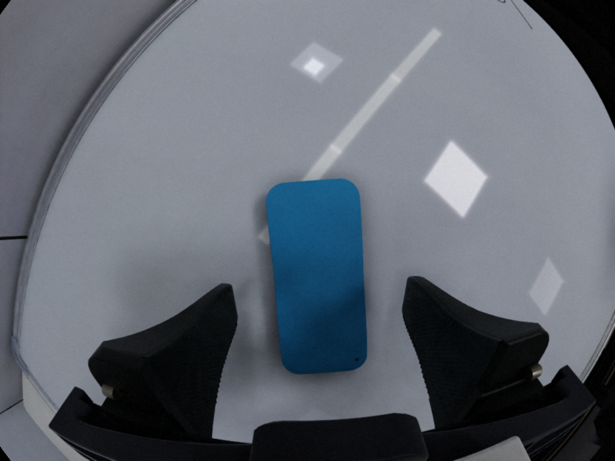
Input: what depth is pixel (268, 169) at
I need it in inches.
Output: 5.8
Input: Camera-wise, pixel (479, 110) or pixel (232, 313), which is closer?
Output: pixel (232, 313)
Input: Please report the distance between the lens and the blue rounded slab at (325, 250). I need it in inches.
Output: 5.2
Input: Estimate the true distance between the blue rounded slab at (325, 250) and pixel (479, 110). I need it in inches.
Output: 5.9
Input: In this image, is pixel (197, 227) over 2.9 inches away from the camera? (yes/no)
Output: Yes
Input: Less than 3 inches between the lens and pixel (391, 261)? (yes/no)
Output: No
